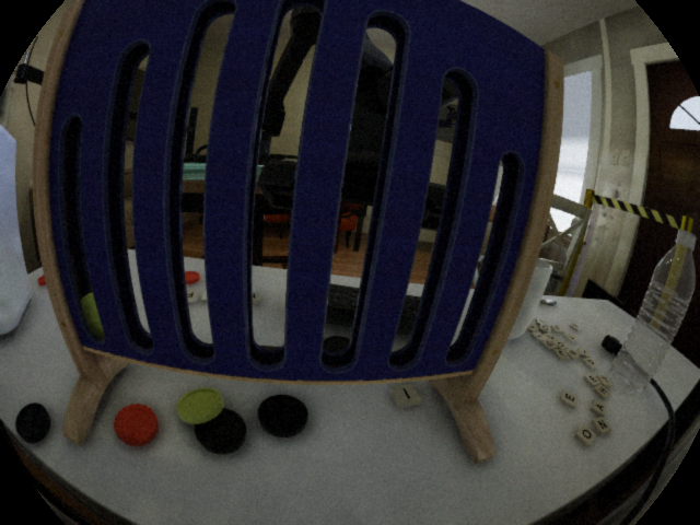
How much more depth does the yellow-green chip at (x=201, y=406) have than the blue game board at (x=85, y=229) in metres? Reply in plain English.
Close to 0.051 metres.
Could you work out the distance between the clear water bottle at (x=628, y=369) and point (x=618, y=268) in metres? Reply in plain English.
The distance is about 1.654 metres.
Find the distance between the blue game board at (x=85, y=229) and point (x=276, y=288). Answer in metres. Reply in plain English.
~0.253 metres
